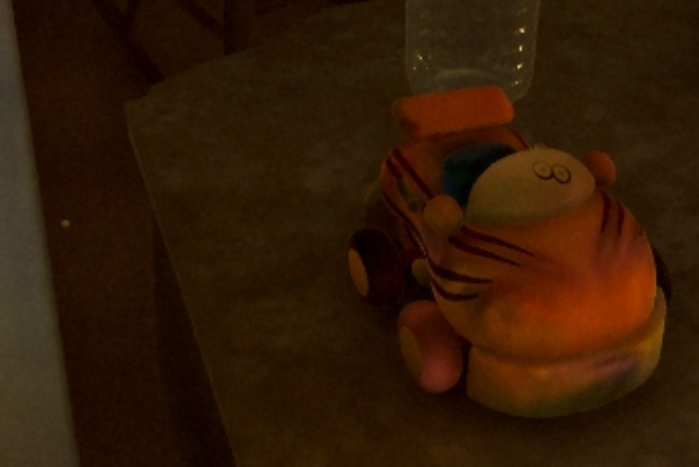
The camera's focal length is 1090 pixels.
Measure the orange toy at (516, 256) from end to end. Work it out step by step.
Actual size ~ 11.4 cm
Endpoints: (365, 206), (668, 307)
Apparent size = sqrt((668 - 365)**2 + (307 - 206)**2) = 319 px
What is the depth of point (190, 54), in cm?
171.8
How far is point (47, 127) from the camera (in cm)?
153.7
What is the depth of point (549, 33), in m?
0.581
